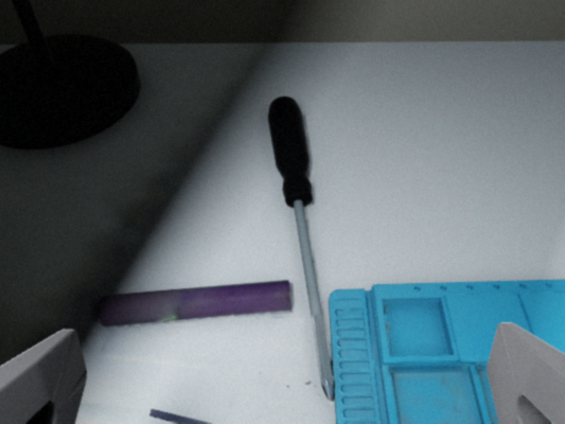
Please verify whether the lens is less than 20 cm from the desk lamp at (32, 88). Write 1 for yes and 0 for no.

0

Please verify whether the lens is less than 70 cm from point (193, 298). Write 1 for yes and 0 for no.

1

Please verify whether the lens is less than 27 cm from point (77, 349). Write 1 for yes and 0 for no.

1

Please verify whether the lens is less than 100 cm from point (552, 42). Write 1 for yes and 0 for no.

1

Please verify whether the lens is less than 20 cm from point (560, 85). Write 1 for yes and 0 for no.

0

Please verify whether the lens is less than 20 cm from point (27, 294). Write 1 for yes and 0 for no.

0

